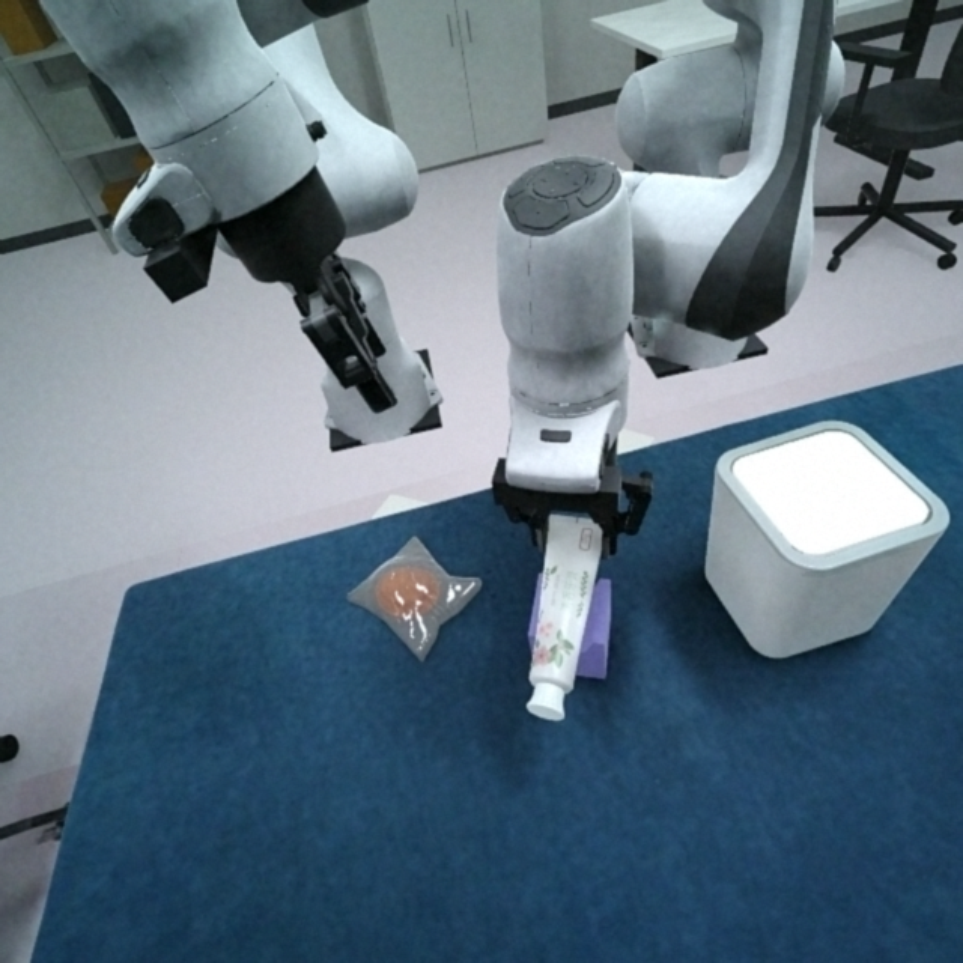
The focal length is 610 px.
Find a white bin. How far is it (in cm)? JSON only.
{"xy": [789, 503], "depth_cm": 51.6}
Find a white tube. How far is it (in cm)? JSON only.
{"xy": [558, 652], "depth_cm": 50.9}
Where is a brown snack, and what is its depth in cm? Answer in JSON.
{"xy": [399, 599], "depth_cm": 67.4}
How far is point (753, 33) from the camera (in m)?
0.640
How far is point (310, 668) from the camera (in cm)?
66.6
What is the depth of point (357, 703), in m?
0.630
